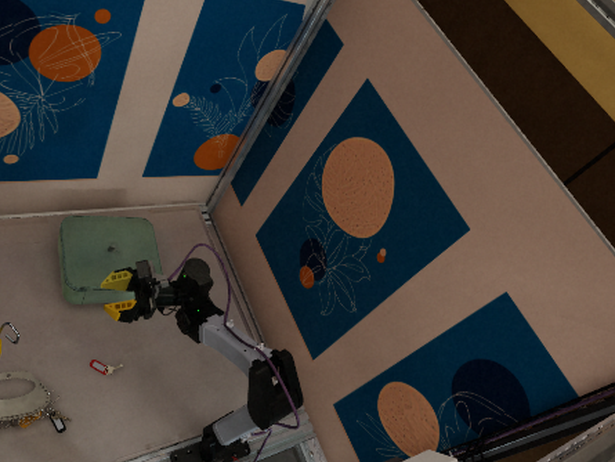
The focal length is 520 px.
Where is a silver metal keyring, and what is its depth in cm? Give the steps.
Position in the image: (28, 403)
Opposite edges: (4, 372), (4, 420)
Size in the image = 420 − 372 = 48 px
Physical size ≈ 11.2 cm
Distance from the camera = focal length × physical size ÷ size in the image = 520 × 11.2 ÷ 48 = 121.3 cm
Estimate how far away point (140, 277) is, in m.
1.030
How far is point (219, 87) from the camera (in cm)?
133.6
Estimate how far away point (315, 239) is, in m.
1.345
